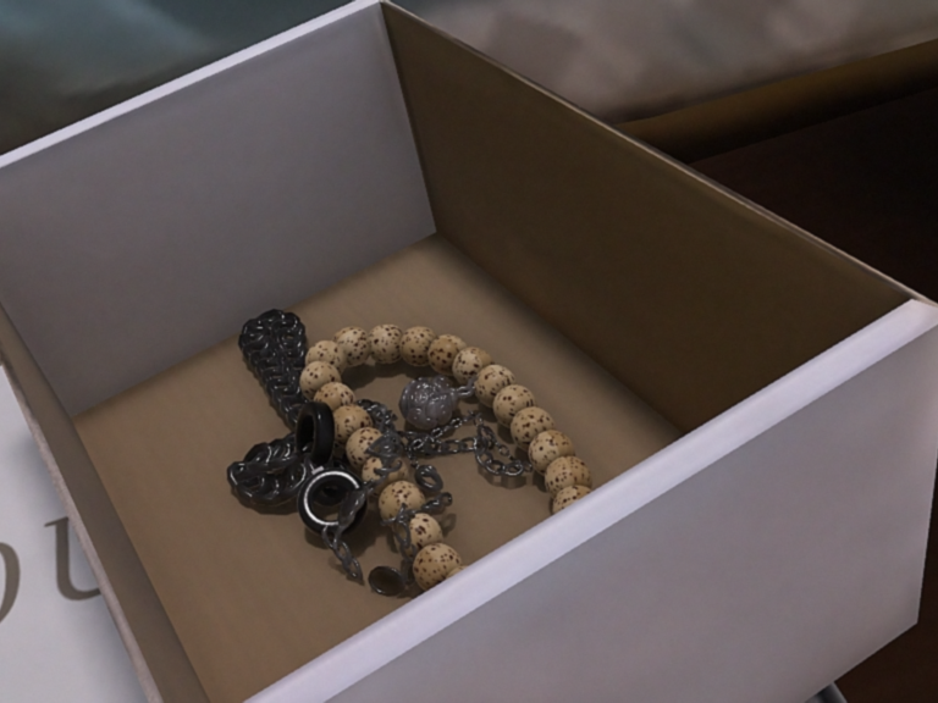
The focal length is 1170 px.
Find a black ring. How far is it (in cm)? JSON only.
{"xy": [316, 424], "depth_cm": 25.6}
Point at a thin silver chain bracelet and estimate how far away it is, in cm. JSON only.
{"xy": [347, 518], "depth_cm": 24.1}
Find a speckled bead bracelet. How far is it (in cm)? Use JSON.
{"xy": [335, 354], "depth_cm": 27.8}
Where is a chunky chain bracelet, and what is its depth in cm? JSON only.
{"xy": [276, 358], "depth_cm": 29.9}
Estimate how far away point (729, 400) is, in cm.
22.8
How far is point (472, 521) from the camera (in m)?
0.247
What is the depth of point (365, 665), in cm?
13.9
